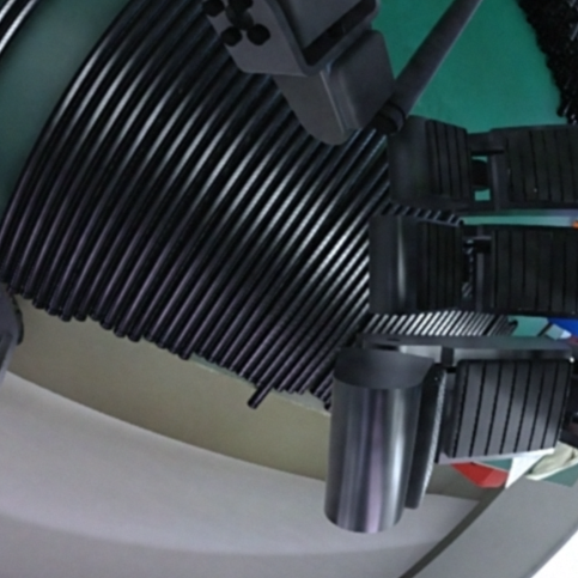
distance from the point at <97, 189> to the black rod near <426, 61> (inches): 5.8
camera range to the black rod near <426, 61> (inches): 3.3
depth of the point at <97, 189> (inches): 6.2
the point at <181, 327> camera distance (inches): 8.0
